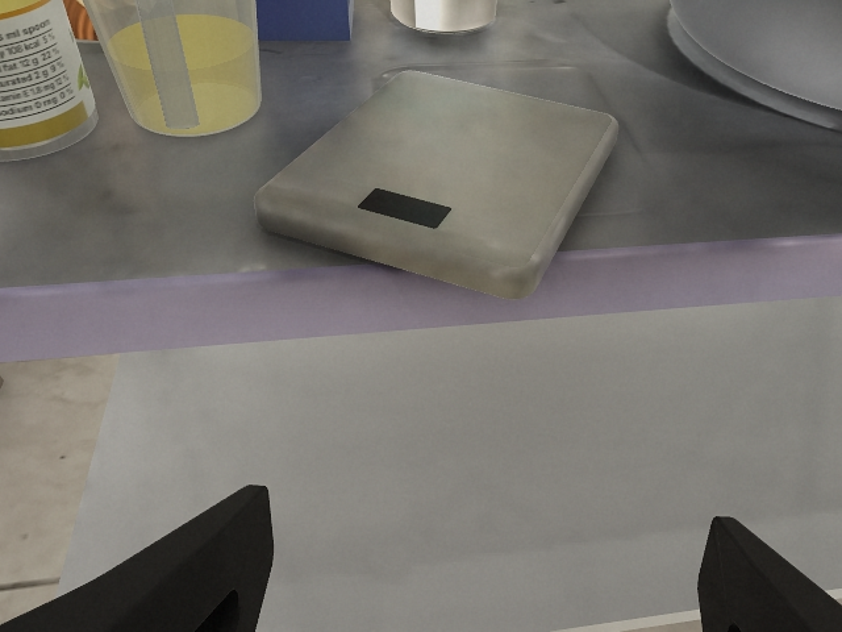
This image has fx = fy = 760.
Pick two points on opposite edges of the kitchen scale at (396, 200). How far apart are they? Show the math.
Physical span: about 13.9 cm
Opposite edges: (321, 138), (577, 212)
Span in the image = sqrt((577 - 321)^2 + (212 - 138)^2) = 266 px
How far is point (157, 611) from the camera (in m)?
0.077
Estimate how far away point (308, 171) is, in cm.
37.0
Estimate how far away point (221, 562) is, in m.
0.093
